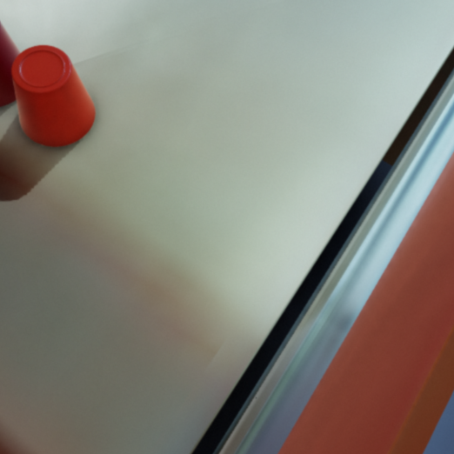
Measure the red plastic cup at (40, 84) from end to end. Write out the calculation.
Physical span ≈ 10.1 cm
Edge pixels: (22, 51), (72, 143)
Span in pixels = √((72 − 22)² + (143 − 51)²) = 105 px
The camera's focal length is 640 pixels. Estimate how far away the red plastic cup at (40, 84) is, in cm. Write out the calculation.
Depth = focal length × physical span ÷ span in pixels = 640 × 10.1 ÷ 105 = 61.6 cm
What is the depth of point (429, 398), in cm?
20.3
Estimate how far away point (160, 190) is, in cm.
63.3
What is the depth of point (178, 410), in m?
0.552
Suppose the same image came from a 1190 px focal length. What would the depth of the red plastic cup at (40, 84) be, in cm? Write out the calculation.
Depth = focal length × physical span ÷ span in pixels = 1190 × 10.1 ÷ 105 = 114.5 cm
